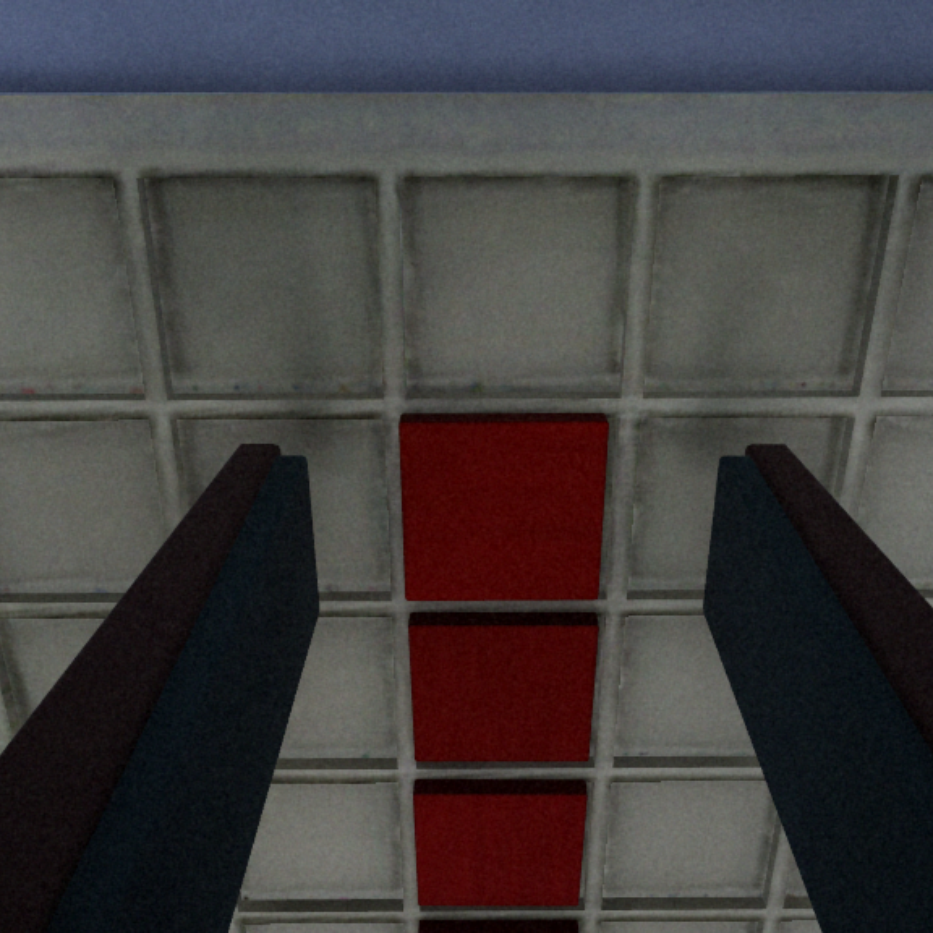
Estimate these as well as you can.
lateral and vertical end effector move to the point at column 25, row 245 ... 0.058m to the left; 0.027m up
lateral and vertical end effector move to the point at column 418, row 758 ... 0.013m to the left; 0.048m down
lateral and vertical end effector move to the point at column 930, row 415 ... 0.053m to the right; 0.006m up
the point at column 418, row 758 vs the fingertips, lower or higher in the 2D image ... lower
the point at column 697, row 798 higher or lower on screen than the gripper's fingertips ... lower
